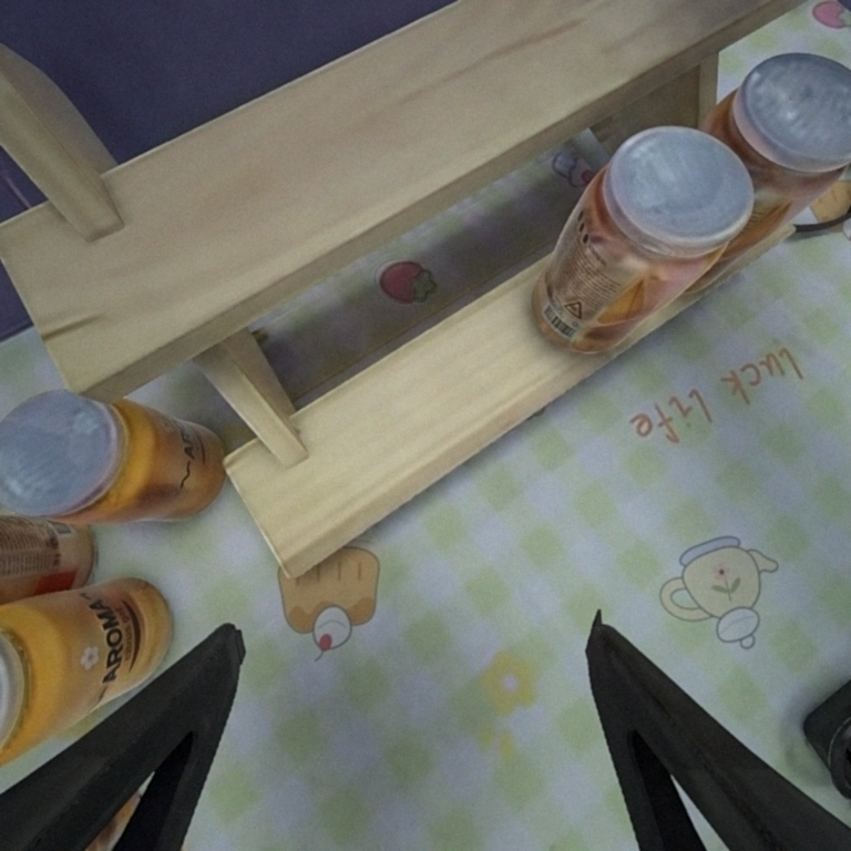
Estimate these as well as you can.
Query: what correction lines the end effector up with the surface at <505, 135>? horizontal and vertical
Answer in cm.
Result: 3.3 cm right / 13.4 cm up
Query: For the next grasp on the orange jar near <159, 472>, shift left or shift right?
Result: Left
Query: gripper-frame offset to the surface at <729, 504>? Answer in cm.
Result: 20.6 cm right / 6.3 cm down / 14.8 cm forward
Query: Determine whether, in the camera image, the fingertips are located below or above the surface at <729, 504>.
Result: Below
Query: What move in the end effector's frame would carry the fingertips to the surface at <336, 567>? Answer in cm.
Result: 5.6 cm left / 9.2 cm down / 11.8 cm forward
